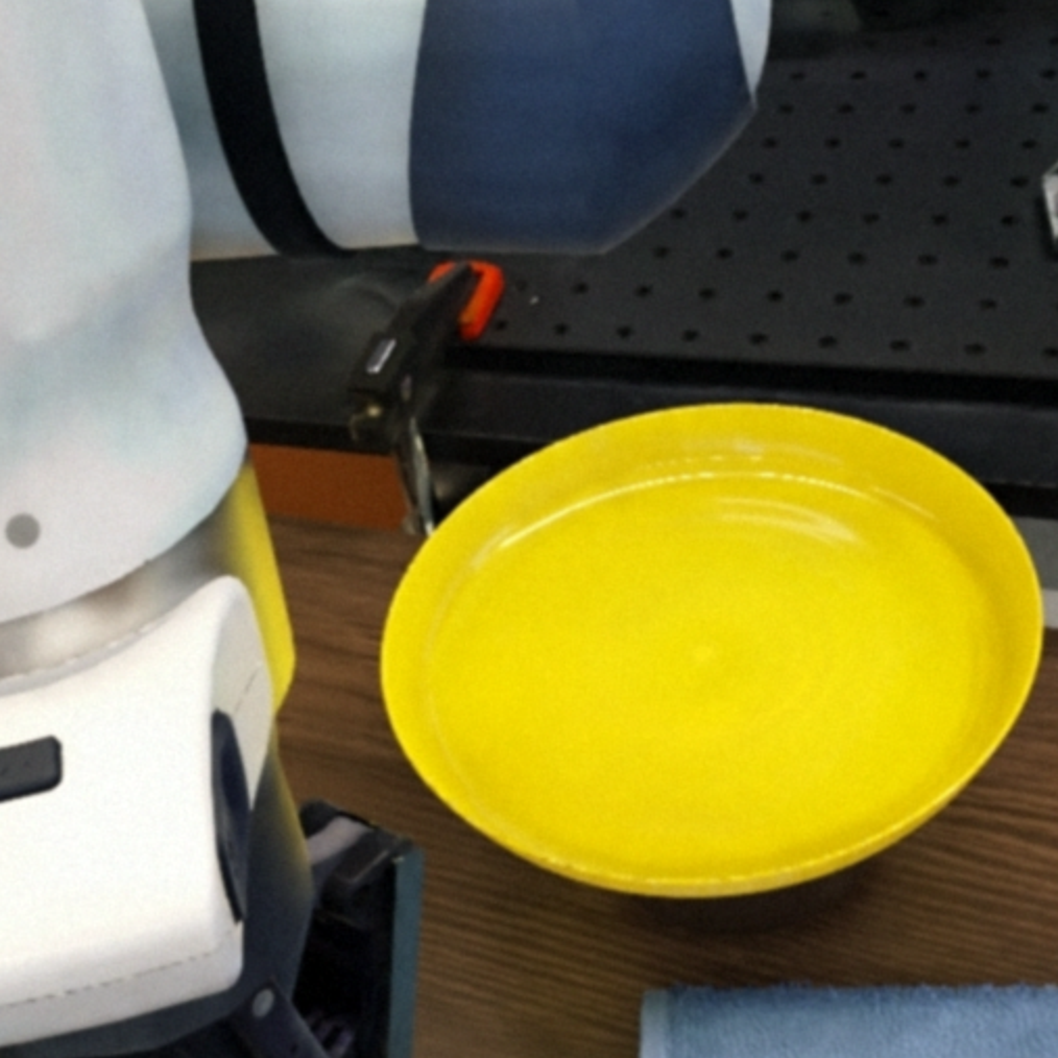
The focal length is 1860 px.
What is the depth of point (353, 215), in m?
0.328
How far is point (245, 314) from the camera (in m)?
0.792
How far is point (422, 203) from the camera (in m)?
0.320
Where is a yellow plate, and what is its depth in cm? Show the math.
Position in the image: (643, 572)
Opposite edges: (381, 651), (1040, 651)
Size in pixels = 1040 - 381 = 659 px
Physical size ≈ 18.4 cm
Depth = focal length · physical size / size in pixels = 1860 · 18.4 / 659 = 51.9 cm
